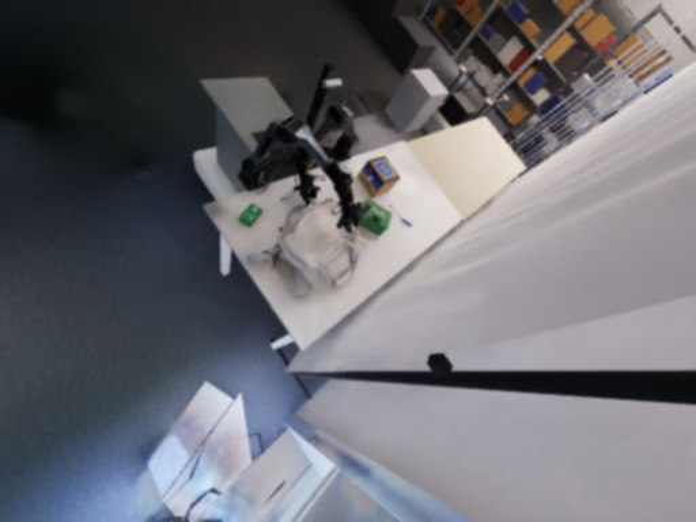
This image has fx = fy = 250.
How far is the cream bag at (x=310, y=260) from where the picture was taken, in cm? 101 centimetres.
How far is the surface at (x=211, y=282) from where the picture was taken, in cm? 164 centimetres.
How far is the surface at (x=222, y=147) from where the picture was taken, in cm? 152 centimetres.
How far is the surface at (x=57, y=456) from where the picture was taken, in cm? 111 centimetres.
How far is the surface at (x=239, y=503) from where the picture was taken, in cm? 126 centimetres.
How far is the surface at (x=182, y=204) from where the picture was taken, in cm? 175 centimetres.
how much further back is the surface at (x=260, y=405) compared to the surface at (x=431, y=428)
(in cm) 79 centimetres.
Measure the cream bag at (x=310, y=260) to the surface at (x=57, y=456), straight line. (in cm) 145 centimetres.
